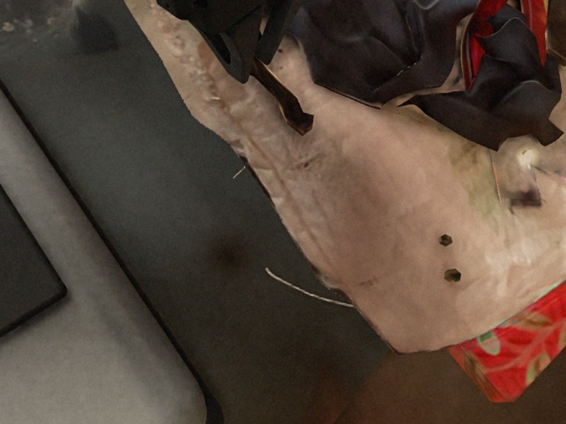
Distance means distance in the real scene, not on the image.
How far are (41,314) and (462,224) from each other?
28.0 cm

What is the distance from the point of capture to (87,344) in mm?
382

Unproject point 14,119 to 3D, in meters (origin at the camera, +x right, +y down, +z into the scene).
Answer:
(-0.216, -0.075, 0.451)

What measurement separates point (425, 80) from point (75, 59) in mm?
480

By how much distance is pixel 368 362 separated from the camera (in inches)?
23.56

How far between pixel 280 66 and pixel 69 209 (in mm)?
199

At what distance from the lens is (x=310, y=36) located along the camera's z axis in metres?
0.35

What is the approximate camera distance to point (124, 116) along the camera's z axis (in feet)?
2.16

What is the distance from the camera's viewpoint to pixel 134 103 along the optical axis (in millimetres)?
664

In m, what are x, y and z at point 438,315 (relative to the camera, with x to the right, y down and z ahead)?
(0.085, 0.056, 0.311)

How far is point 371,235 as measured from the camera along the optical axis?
0.32 meters

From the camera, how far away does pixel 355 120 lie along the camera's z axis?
1.133 ft

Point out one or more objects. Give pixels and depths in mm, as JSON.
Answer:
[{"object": "dark brown spanner", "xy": [280, 95], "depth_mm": 324}]

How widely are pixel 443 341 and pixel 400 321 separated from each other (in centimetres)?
2.5

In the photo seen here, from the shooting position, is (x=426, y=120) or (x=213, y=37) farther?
(x=426, y=120)

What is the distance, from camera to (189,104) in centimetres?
33.4

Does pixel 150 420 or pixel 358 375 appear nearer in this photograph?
pixel 150 420

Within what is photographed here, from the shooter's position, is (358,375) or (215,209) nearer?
(358,375)
